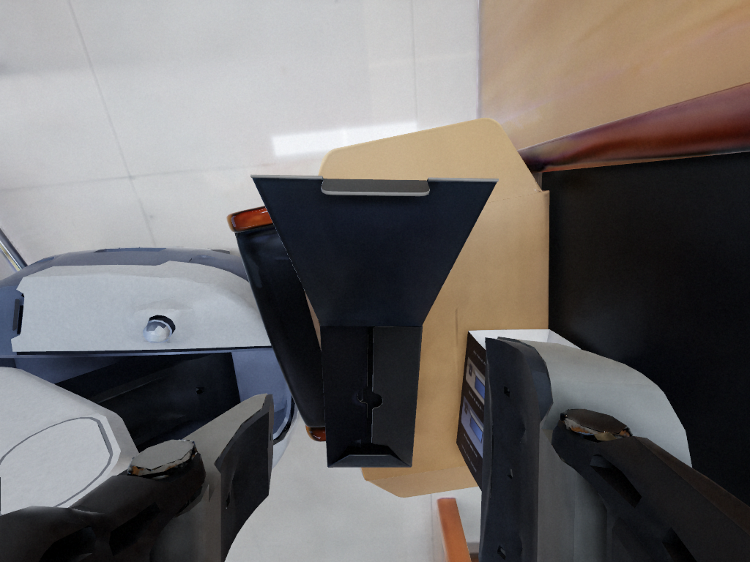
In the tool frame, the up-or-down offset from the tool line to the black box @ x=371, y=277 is 5 cm up.
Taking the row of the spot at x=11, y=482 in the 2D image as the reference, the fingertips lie above it.
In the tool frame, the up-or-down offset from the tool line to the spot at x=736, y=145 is 11 cm up.
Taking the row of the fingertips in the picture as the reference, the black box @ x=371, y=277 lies above it.
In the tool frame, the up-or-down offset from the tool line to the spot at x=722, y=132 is 12 cm up.
